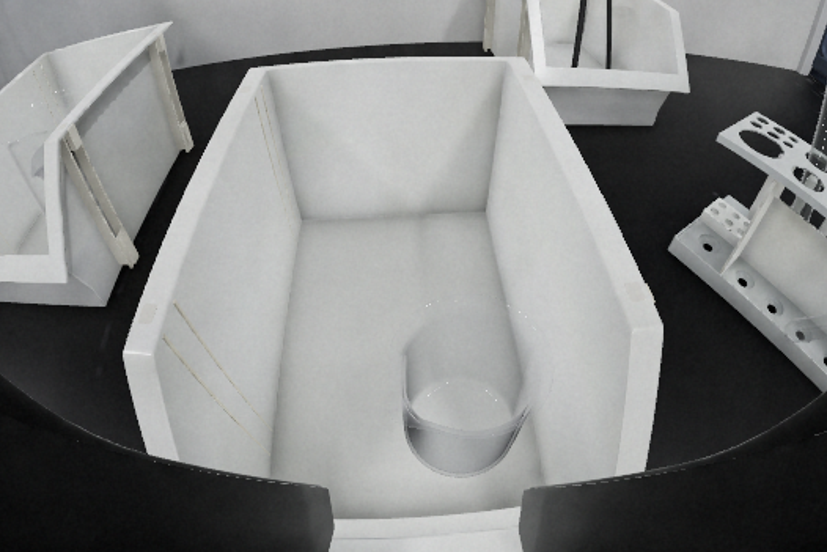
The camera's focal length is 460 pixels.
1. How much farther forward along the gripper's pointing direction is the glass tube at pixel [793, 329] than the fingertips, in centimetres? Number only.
13.0
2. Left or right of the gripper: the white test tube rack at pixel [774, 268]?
right
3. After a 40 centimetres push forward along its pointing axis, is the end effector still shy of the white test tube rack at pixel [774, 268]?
no
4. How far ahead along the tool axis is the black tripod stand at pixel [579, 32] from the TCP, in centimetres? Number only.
31.6
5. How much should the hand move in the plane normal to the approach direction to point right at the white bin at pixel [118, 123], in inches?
8.5 left and 3.8 up
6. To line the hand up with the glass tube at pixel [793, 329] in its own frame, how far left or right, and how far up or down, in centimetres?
21.4 right and 2.6 down
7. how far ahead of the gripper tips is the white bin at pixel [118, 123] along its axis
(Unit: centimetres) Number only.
19.8
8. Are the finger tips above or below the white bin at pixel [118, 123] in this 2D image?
below
